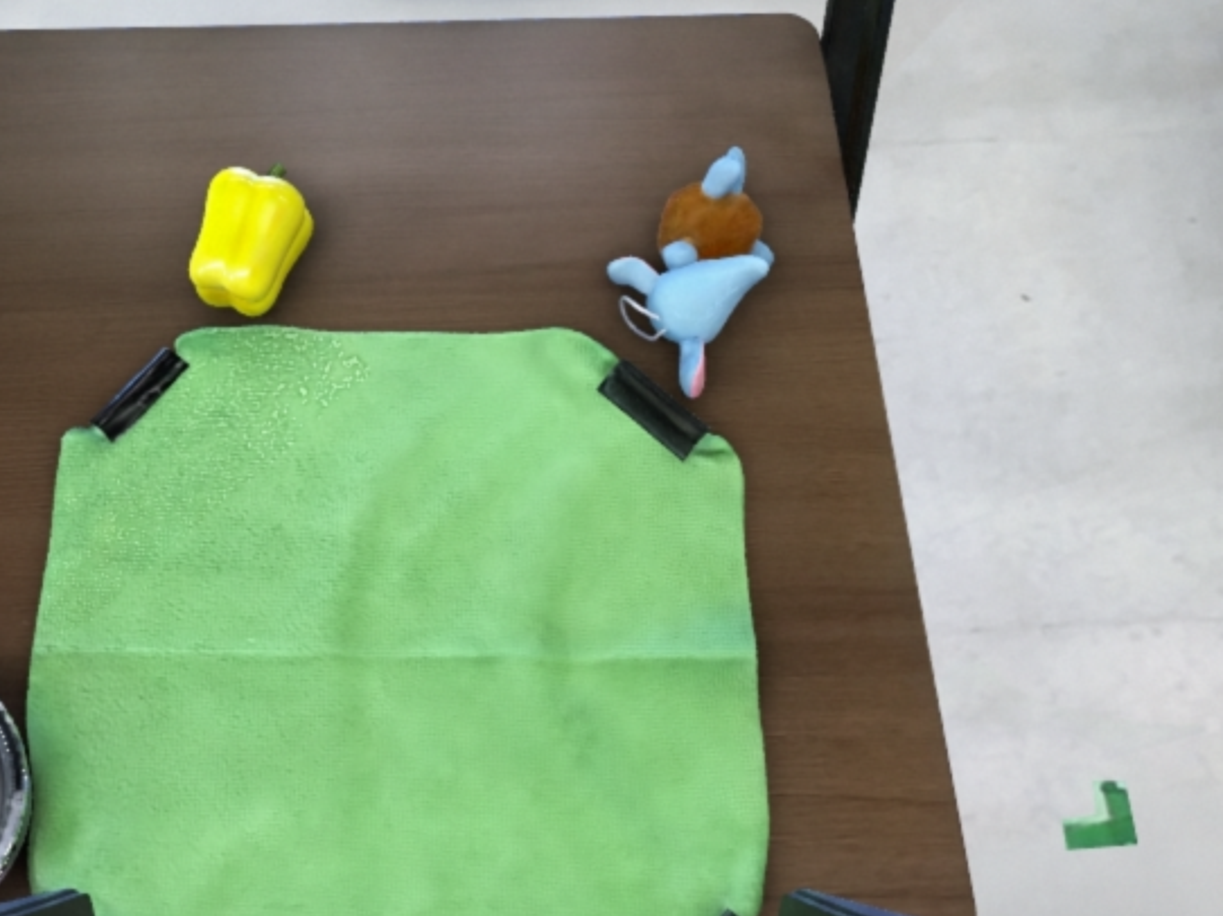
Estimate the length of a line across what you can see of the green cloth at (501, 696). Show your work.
True span ≈ 29.3 cm
Opposite edges: (27, 696), (758, 696)
Apparent span = 758 − 27 = 731 px
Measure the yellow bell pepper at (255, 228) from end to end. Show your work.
True span ≈ 6.9 cm
Opposite edges: (235, 308), (271, 167)
Apparent span = √((271 − 235)² + (308 − 167)²) = 146 px
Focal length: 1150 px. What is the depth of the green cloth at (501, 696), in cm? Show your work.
Distance = focal length × true span ÷ apparent span = 1150 × 29.3 ÷ 731 = 46.1 cm
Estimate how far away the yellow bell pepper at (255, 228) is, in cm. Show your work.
Distance = focal length × true span ÷ apparent span = 1150 × 6.9 ÷ 146 = 54.3 cm
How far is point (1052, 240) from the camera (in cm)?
137.4
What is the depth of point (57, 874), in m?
0.434
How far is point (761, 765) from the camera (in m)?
0.453
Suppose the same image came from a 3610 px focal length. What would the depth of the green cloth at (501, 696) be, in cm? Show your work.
Distance = focal length × true span ÷ apparent span = 3610 × 29.3 ÷ 731 = 144.7 cm
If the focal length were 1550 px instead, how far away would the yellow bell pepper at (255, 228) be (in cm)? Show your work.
Distance = focal length × true span ÷ apparent span = 1550 × 6.9 ÷ 146 = 73.3 cm
